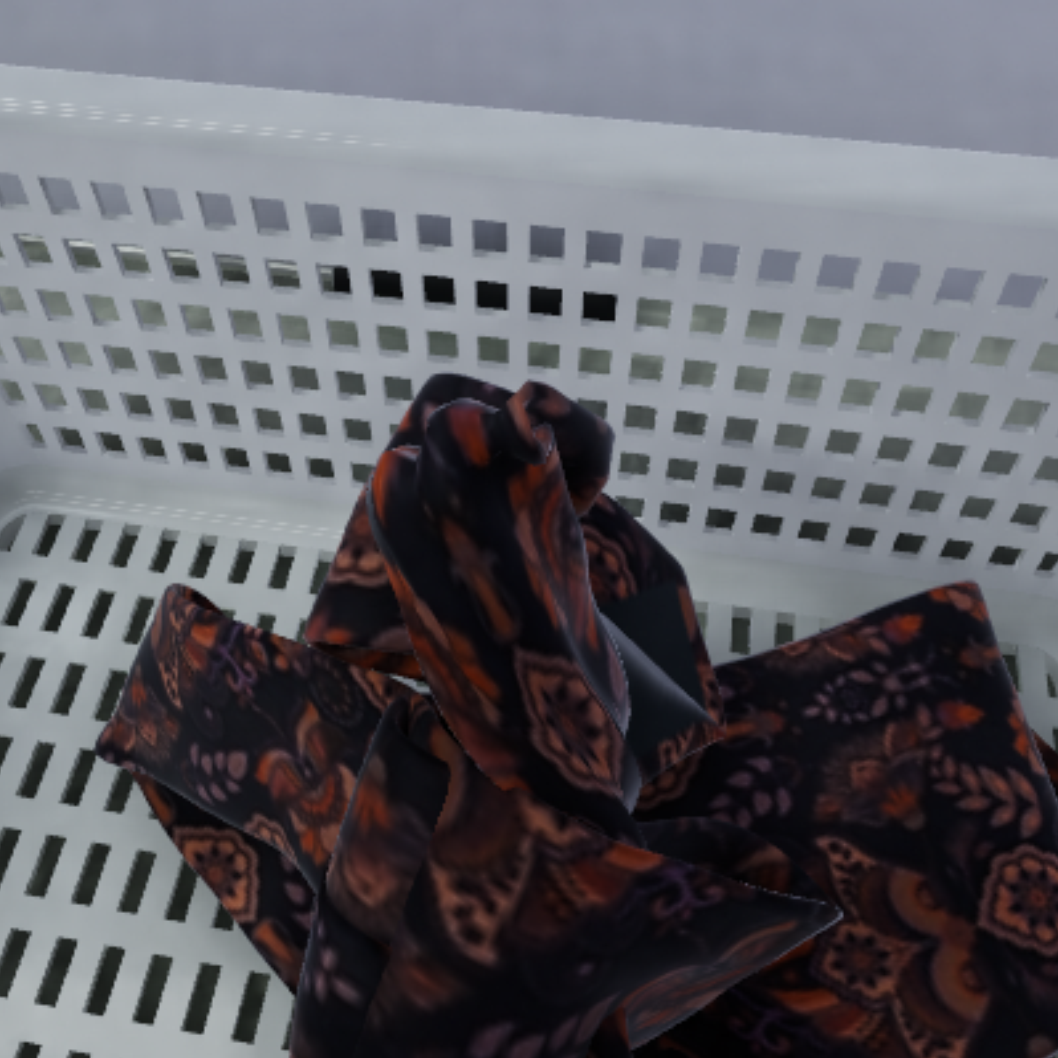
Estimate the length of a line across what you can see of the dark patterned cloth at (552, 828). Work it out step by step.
True size ~ 15.0 cm
Opposite edges: (272, 970), (986, 609)
Size in pixels = sqrt((986 - 272)**2 + (970 - 609)**2) = 800 px
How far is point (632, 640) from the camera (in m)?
0.140
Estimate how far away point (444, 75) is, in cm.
23.7
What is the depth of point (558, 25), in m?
0.220
